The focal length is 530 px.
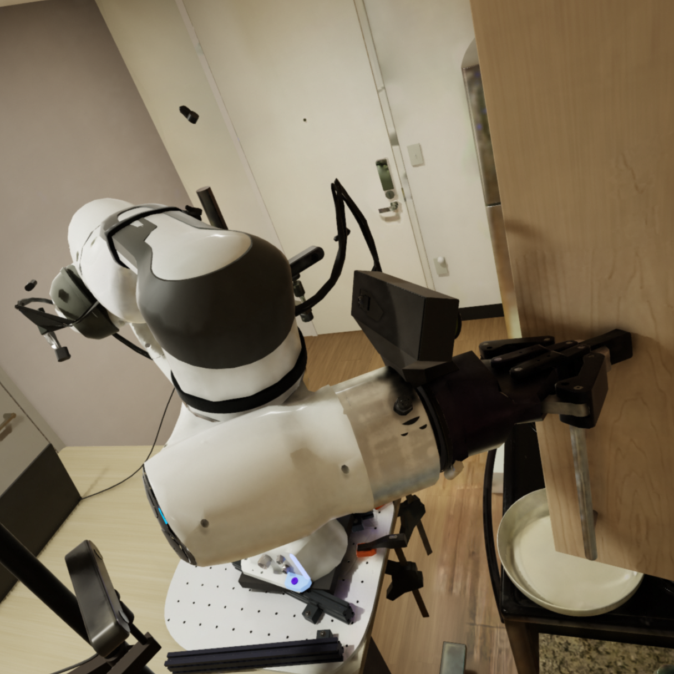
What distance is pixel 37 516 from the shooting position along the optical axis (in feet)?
4.481

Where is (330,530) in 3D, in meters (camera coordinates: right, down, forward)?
(-0.012, 0.368, 1.013)

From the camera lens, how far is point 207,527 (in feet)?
1.002

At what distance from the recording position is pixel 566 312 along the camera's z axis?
1.381 feet

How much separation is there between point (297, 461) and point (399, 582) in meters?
0.918

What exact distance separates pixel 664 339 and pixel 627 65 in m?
0.200

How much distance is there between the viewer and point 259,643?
987 millimetres

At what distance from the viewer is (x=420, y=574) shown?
1.101m

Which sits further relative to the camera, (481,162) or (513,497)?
(481,162)

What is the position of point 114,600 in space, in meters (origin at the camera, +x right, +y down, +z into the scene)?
(-0.258, 0.305, 0.619)

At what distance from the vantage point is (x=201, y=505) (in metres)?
0.305

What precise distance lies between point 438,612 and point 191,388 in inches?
80.24

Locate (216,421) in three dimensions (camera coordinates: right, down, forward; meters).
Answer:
(-0.085, 0.060, 0.376)

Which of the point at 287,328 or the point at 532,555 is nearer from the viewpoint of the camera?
the point at 287,328

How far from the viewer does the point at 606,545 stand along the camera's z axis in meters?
0.571

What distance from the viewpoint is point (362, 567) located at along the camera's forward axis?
1.047m

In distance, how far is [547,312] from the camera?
429mm

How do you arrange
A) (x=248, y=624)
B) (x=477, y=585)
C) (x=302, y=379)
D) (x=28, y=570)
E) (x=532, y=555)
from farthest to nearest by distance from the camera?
(x=477, y=585)
(x=532, y=555)
(x=248, y=624)
(x=28, y=570)
(x=302, y=379)

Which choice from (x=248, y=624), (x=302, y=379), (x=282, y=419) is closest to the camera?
(x=282, y=419)

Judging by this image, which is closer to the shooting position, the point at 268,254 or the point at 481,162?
the point at 268,254

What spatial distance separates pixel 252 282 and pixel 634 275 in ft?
0.885

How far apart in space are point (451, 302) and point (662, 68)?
17.9 cm

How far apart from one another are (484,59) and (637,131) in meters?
0.105
